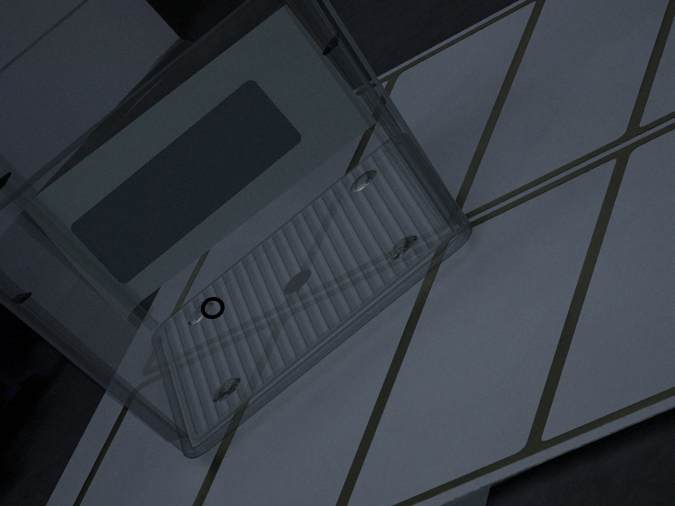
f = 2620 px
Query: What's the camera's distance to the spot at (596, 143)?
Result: Close to 0.583 metres.
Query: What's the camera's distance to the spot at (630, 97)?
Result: Close to 0.590 metres.
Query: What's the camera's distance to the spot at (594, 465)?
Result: Close to 0.483 metres.
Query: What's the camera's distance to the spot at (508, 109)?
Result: Close to 0.633 metres.
